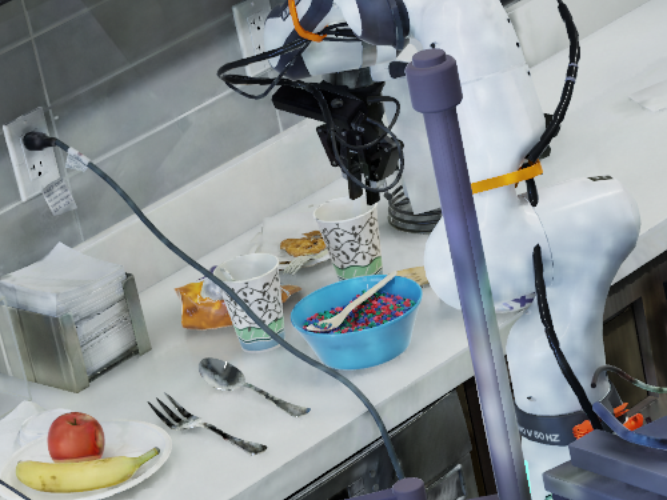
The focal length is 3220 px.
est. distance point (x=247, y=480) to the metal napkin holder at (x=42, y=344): 47 cm.
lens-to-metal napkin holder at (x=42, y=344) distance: 428 cm.
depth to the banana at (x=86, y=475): 398 cm.
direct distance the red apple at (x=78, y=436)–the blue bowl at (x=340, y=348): 37 cm.
